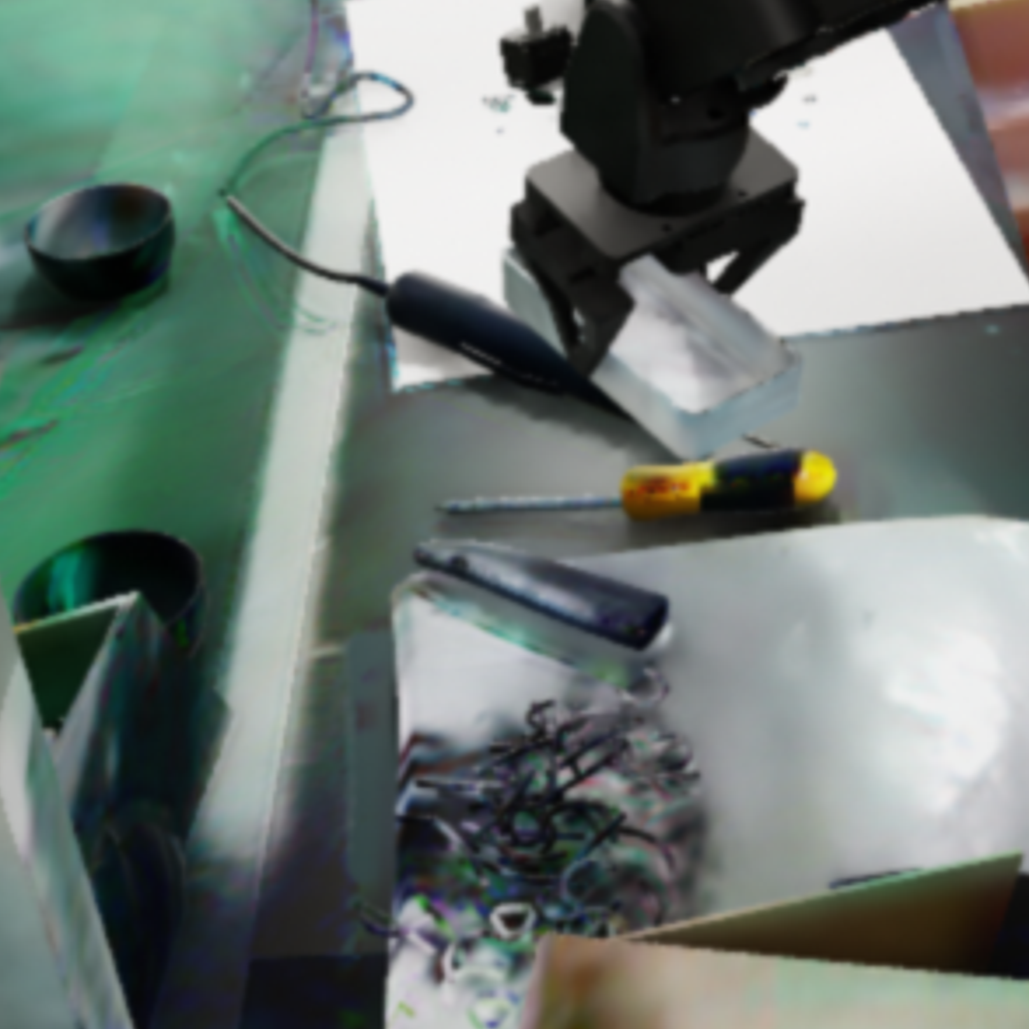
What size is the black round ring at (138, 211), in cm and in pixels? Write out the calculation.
Real size ≈ 9.2 cm
Opposite edges: (24, 241), (175, 241)
Size in pixels = 175 − 24 = 151 px
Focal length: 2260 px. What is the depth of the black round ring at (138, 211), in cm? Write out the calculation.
Depth = focal length × real size ÷ size in pixels = 2260 × 9.2 ÷ 151 = 137.7 cm
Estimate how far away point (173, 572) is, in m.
1.07
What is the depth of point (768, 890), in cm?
83.2
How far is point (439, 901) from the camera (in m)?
0.85
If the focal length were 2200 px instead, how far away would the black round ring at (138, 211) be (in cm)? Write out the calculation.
Depth = focal length × real size ÷ size in pixels = 2200 × 9.2 ÷ 151 = 134.0 cm
